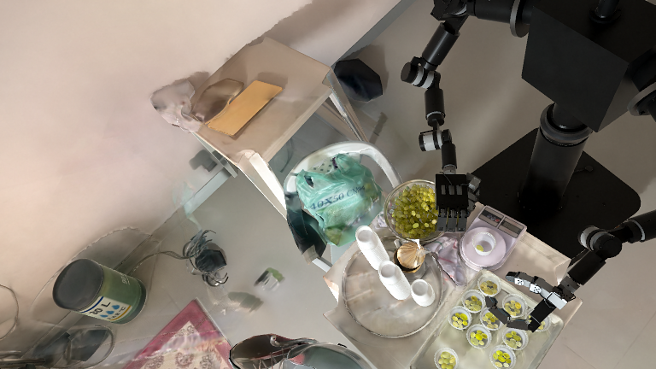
how long is the yellow-tan board actually, not in the image
Use feet. -> 1.2
I'm trying to figure out if the green plastic bag @ (325,202) or the yellow-tan board is closer to the camera. Which? -> green plastic bag
